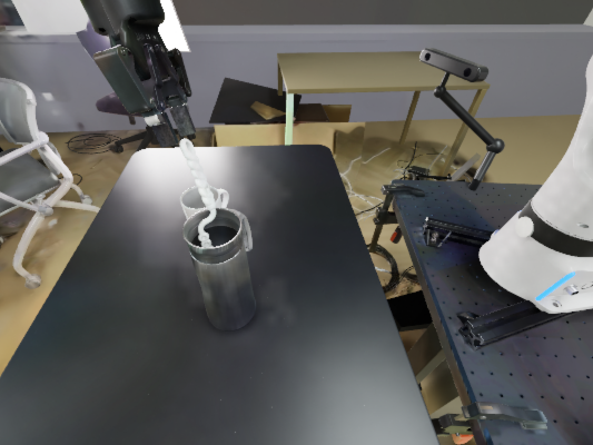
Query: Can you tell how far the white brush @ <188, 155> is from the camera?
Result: 37.0 cm.
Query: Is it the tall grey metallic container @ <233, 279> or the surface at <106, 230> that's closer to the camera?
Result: The tall grey metallic container @ <233, 279>.
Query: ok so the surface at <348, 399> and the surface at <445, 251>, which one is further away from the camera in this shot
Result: The surface at <445, 251>.
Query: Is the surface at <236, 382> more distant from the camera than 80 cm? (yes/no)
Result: No.
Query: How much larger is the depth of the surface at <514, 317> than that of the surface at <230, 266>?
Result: 7.6 cm.
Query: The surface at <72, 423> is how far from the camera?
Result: 41.8 cm.
